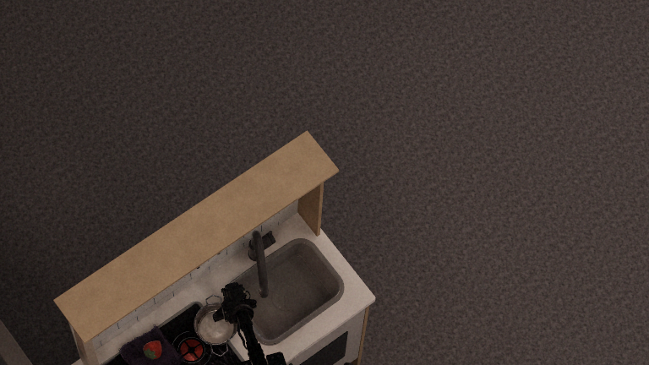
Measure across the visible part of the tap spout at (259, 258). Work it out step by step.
Physical size ~ 15.6 cm
Opposite edges: (255, 230), (265, 297)
Size in pixels = sqrt((265 - 255)**2 + (297 - 230)**2) = 68 px
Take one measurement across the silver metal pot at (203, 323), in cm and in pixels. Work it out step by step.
Physical size ~ 11.4 cm
Opposite edges: (203, 306), (228, 348)
Size in pixels = sqrt((228 - 203)**2 + (348 - 306)**2) = 49 px
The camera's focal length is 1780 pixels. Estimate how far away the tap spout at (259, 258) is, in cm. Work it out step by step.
Distance = focal length * physical size / size in pixels = 1780 * 15.6 / 68 = 408.4 cm
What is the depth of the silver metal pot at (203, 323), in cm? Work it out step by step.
Distance = focal length * physical size / size in pixels = 1780 * 11.4 / 49 = 414.1 cm
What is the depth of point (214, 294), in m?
4.068
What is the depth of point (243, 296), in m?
3.811
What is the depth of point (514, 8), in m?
5.104
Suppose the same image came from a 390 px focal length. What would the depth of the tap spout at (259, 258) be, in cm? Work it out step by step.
Distance = focal length * physical size / size in pixels = 390 * 15.6 / 68 = 89.5 cm
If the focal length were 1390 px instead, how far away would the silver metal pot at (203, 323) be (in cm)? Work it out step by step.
Distance = focal length * physical size / size in pixels = 1390 * 11.4 / 49 = 323.4 cm
